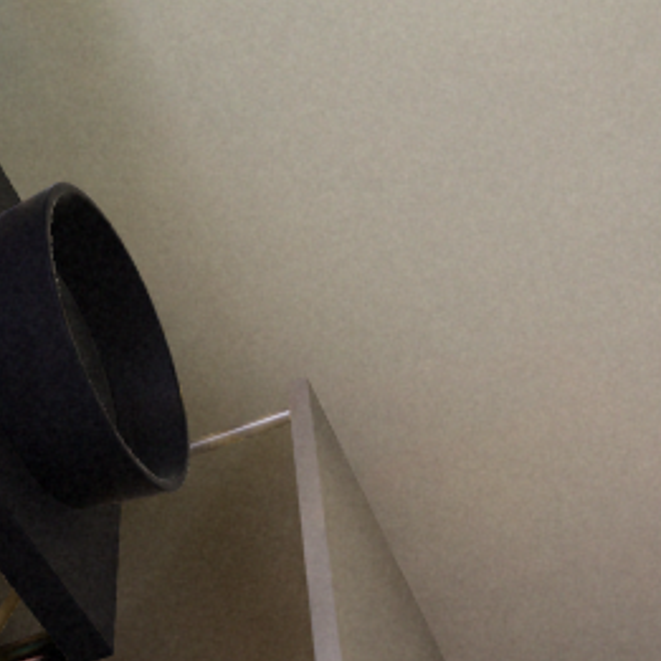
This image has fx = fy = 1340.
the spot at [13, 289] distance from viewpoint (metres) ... 1.35
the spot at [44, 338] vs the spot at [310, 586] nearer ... spot at [44, 338]
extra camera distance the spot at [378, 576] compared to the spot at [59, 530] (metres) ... 0.68
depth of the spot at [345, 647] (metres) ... 1.66
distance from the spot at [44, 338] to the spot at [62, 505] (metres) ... 0.22
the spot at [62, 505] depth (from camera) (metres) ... 1.45
